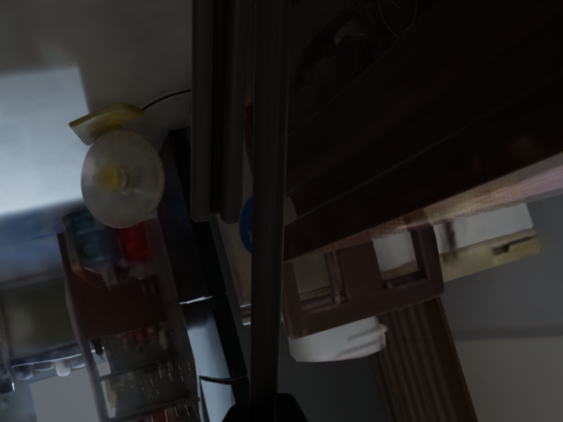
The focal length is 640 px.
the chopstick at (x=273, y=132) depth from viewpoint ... 4.1 in.
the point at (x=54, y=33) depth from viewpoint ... 66.2 in.
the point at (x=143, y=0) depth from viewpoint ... 64.7 in.
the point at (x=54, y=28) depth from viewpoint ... 65.2 in.
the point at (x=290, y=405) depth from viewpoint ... 4.1 in.
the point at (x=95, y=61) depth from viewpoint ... 75.3 in.
